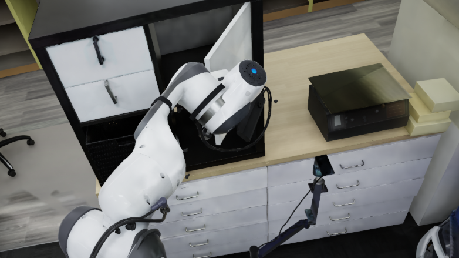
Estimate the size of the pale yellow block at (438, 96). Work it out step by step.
Physical size ≈ 17.9 cm
Edges: (423, 80), (453, 111)
Size in the image = √((453 - 423)² + (111 - 80)²) = 43 px
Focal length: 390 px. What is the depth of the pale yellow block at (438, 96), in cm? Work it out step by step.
Distance from the camera = focal length · physical size / size in the image = 390 · 17.9 / 43 = 162.3 cm
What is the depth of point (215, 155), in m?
1.77
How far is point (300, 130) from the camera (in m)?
1.85
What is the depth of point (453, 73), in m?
1.76
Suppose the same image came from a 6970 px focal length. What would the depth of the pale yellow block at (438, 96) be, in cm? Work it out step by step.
Distance from the camera = focal length · physical size / size in the image = 6970 · 17.9 / 43 = 2901.5 cm
